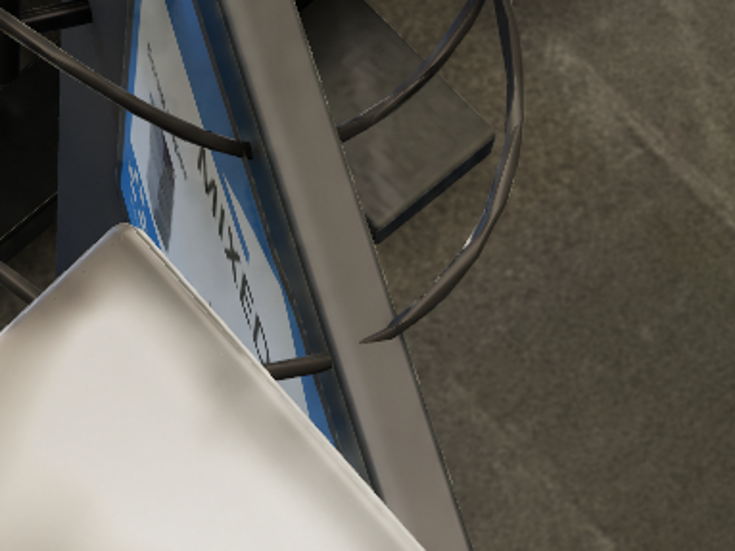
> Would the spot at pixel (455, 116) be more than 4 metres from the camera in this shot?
no
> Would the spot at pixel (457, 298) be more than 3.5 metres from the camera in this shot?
no
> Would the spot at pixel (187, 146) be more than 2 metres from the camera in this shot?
no
